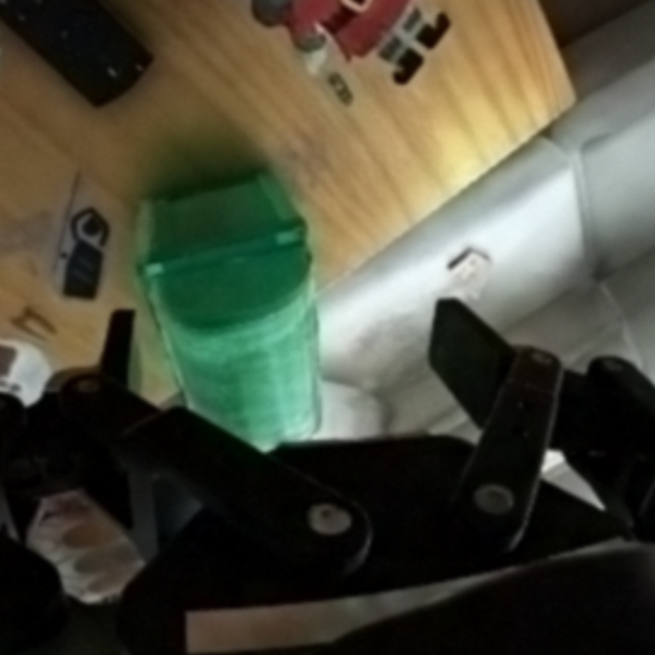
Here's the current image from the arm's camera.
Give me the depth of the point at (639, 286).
around 1351 mm
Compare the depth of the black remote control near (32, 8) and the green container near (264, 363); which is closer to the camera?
the black remote control
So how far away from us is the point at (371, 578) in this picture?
around 71 mm
